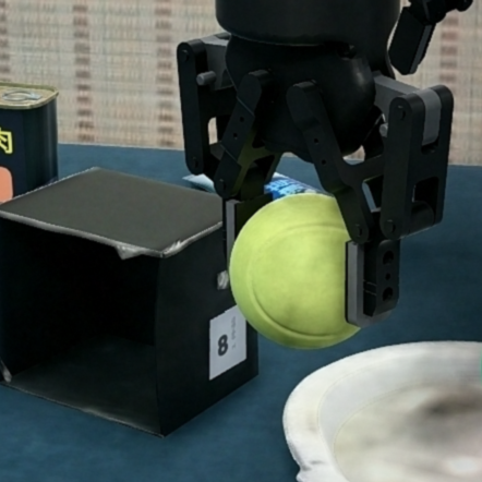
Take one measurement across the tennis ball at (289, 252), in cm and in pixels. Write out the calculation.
Physical size ≈ 6.5 cm
Edge pixels: (283, 196), (300, 348)
Apparent size = √((300 - 283)² + (348 - 196)²) = 153 px
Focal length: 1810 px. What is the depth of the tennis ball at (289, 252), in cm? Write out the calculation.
Distance from the camera = focal length × physical size / apparent size = 1810 × 6.5 / 153 = 76.9 cm
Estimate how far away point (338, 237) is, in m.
0.746
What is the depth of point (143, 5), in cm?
132.9
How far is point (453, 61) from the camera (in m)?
1.280
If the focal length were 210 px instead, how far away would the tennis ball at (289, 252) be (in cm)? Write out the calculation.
Distance from the camera = focal length × physical size / apparent size = 210 × 6.5 / 153 = 8.9 cm
